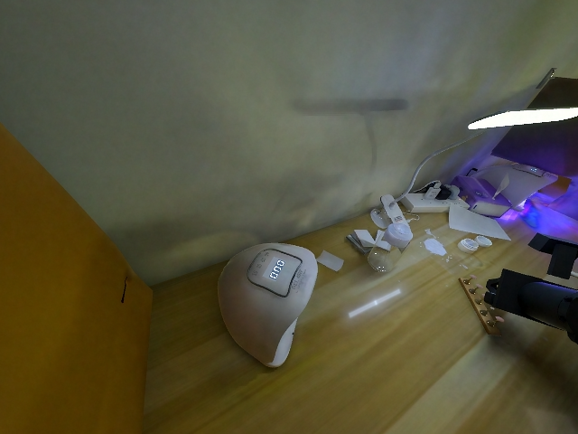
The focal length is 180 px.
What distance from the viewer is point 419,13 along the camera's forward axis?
28.3 centimetres

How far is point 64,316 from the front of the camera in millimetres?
180

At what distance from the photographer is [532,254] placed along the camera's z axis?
473mm

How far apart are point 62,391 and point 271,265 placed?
0.237 metres

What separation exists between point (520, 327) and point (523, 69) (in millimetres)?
655

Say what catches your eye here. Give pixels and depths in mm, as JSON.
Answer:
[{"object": "white paper sheet", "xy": [473, 221], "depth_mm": 556}, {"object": "white power strip", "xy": [436, 206], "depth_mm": 566}, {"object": "clear plastic bottle", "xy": [388, 247], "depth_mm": 366}, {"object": "white desk lamp", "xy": [561, 113], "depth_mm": 241}, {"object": "white nail lamp", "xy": [253, 316], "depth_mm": 268}, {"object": "purple tissue box", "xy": [486, 203], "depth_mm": 555}]

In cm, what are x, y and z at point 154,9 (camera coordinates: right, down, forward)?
(-13.1, -20.3, 17.6)

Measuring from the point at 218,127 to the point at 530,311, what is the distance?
21.25 inches

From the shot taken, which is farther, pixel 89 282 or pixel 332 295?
pixel 332 295

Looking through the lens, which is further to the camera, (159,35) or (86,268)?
(86,268)

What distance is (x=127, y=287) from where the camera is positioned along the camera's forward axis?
0.958ft

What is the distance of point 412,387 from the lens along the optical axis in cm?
27.5

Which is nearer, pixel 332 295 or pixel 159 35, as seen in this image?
pixel 159 35

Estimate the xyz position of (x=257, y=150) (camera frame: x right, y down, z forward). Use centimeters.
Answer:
(-5.4, -11.5, 31.1)

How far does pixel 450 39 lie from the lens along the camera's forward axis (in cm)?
33.5

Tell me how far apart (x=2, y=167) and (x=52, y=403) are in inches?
8.28

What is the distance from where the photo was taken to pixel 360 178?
482 millimetres

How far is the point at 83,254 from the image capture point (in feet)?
0.736
